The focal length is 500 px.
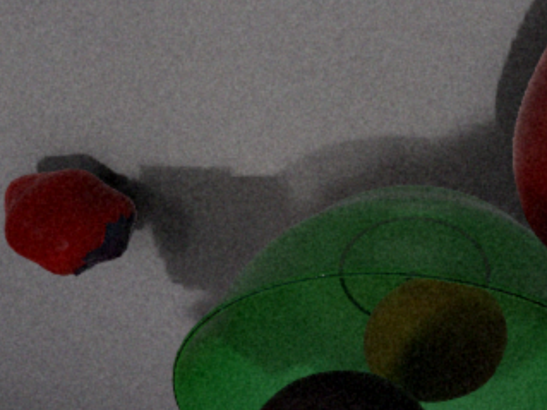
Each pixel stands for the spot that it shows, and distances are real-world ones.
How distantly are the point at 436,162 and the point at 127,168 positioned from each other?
4.91 inches

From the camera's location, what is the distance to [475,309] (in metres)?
0.170

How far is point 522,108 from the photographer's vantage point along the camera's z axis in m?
0.129

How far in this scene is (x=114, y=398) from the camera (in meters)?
0.350

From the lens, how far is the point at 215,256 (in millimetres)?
241

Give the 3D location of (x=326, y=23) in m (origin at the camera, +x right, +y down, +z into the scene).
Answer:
(0.018, -0.052, 0.170)

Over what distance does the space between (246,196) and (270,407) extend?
0.385 feet

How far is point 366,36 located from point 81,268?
134 millimetres

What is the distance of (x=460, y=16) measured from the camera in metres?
0.157

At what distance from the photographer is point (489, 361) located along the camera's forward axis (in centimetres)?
16.7

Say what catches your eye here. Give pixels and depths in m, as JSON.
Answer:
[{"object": "small red fruit", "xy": [91, 211], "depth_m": 0.201}]

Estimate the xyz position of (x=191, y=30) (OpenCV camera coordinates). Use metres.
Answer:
(-0.024, -0.052, 0.184)

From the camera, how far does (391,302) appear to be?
187 millimetres

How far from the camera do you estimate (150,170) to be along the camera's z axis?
0.729 ft
